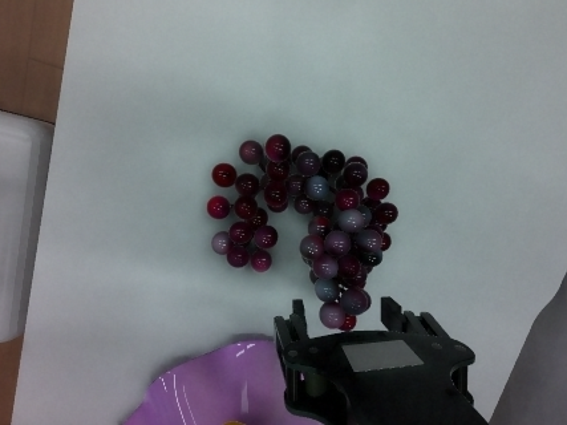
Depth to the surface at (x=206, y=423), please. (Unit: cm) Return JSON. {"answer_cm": 19.1}
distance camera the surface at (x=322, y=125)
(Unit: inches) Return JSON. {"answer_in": 8.5}
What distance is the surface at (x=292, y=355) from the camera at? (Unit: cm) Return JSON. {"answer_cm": 12.1}
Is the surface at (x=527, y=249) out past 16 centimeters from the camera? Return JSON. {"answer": true}
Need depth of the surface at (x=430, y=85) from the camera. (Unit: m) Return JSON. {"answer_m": 0.240}
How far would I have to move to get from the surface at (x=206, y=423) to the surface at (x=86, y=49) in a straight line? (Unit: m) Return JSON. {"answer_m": 0.269}
